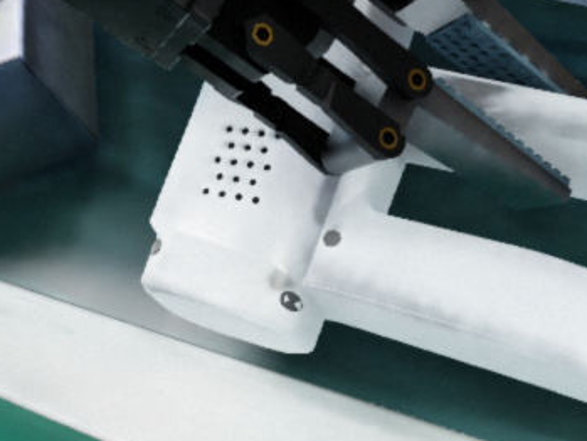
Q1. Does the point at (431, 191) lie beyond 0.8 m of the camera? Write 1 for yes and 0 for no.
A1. 0

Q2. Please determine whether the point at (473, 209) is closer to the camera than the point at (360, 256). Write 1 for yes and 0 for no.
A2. 0

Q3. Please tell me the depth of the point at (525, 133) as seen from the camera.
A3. 0.242 m

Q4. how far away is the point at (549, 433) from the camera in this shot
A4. 0.258 m

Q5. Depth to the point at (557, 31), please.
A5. 0.330 m

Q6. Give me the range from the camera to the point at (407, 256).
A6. 0.234 m

